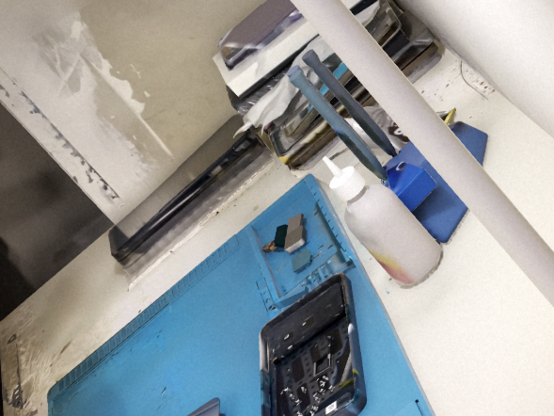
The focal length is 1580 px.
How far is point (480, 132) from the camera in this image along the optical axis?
43.92 inches

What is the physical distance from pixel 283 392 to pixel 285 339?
0.06 metres

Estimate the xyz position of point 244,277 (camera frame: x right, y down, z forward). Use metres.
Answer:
(-0.026, 0.054, 1.225)

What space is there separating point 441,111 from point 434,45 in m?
0.10

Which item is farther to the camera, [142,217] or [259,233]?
[142,217]

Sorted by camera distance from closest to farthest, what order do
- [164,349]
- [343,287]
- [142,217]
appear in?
[343,287] → [164,349] → [142,217]

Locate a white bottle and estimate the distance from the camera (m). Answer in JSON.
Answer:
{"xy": [399, 257], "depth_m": 1.023}

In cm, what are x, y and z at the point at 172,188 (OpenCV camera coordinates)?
(-9.3, -1.7, 139.7)

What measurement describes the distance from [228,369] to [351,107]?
20.7cm

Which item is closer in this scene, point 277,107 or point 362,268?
point 362,268

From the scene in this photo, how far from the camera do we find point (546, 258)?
50.3 cm

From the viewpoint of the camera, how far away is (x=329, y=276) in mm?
1116

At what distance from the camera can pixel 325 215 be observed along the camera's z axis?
3.889 ft

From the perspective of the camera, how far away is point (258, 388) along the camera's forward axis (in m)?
1.08

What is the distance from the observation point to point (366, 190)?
101.8 centimetres

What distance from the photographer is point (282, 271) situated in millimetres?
1185

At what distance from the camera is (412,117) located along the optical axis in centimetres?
48.5

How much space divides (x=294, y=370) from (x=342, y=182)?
0.14 meters
